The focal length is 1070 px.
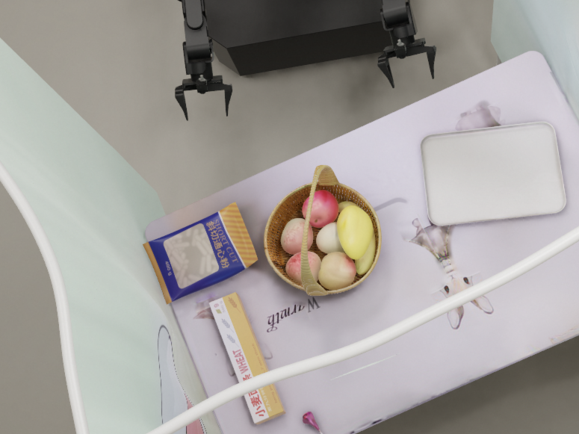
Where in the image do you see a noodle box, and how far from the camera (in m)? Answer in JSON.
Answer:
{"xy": [244, 359], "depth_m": 2.302}

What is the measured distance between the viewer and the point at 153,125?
332.7cm

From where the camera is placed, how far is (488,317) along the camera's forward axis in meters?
2.28

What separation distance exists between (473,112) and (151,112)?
1264 mm

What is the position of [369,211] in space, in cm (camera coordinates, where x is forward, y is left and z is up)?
(232.9, -17.5, 1.1)

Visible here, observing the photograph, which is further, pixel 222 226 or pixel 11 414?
pixel 11 414

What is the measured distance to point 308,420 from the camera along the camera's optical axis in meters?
2.26

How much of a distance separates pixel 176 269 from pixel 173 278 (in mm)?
21

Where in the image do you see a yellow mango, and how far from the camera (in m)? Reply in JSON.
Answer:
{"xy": [353, 242], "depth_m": 2.248}

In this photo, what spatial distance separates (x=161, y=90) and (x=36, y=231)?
6.560 feet

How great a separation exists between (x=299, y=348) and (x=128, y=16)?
5.076ft

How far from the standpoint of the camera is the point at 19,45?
3.47 m

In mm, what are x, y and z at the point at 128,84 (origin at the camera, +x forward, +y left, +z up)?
(3376, 508, 417)

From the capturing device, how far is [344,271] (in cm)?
227.0

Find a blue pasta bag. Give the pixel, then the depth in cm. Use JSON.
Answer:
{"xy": [200, 264], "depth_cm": 235.1}

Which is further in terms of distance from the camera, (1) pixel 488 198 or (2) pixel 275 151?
(2) pixel 275 151

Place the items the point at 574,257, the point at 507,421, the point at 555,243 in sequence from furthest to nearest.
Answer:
the point at 507,421
the point at 574,257
the point at 555,243

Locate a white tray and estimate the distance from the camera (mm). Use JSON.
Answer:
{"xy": [453, 193], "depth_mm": 2360}

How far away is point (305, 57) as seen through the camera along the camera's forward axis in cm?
321.3

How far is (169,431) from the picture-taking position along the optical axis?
1305mm

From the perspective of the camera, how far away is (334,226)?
2309mm
